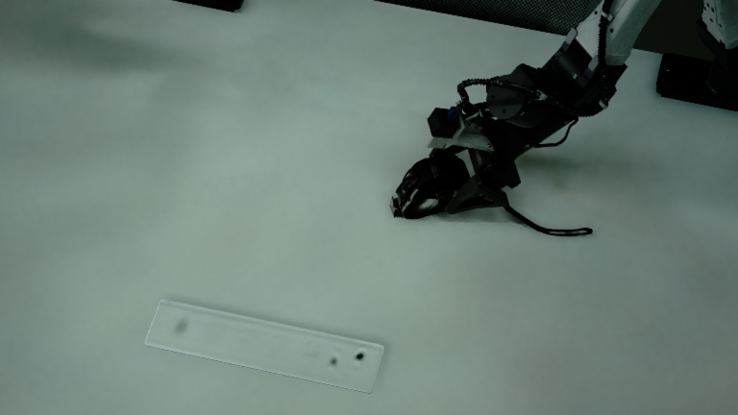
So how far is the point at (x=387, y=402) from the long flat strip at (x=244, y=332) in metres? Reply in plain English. The long flat strip at (x=244, y=332) lies at a distance from the point at (x=387, y=402) of about 0.21 m.
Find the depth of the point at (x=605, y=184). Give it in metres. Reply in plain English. Along the camera's viewing axis, the point at (x=605, y=184) is 2.57 m out.
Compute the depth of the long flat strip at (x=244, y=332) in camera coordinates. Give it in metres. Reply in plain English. The distance from the camera to the long flat strip at (x=244, y=332) is 2.43 m.
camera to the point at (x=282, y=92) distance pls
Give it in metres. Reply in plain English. The range from the camera to the point at (x=282, y=92) is 2.67 m.
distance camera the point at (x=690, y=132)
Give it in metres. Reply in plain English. The camera's distance to the point at (x=690, y=132) comes out to 2.63 m.
